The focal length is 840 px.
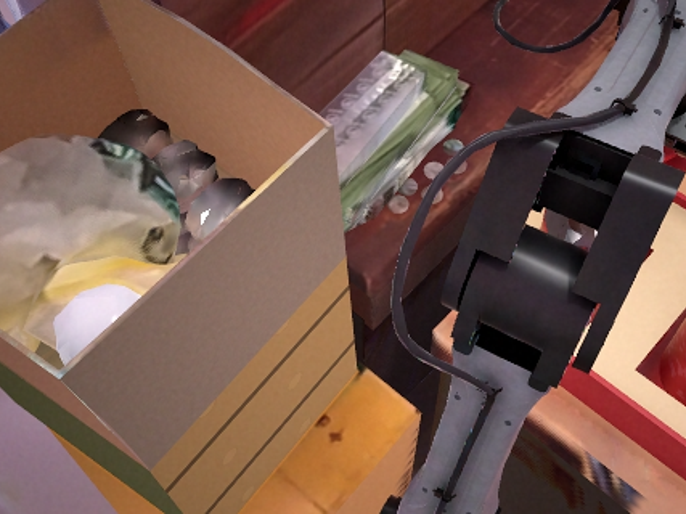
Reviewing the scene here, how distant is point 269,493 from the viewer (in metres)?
0.88

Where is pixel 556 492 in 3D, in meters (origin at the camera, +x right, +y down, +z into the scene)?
(0.236, 0.260, 0.930)

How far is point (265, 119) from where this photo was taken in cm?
66.1

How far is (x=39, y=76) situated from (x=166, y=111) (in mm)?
124

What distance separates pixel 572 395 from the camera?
0.83 m

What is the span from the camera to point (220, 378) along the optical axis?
666 millimetres

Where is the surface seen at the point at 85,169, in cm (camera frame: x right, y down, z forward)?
(-22.1, -7.5, 72.7)

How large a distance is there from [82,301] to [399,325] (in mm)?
242

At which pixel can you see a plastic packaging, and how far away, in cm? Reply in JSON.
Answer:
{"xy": [379, 90], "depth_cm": 93.3}

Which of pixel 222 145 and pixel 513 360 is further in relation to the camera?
pixel 222 145

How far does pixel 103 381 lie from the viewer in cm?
53.1

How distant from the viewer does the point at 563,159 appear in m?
0.45

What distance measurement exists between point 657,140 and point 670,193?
0.04 metres

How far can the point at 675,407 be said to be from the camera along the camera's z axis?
0.77m

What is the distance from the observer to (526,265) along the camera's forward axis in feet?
1.48

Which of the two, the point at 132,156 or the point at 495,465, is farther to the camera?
the point at 132,156

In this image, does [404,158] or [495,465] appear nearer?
[495,465]

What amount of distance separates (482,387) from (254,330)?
240 mm
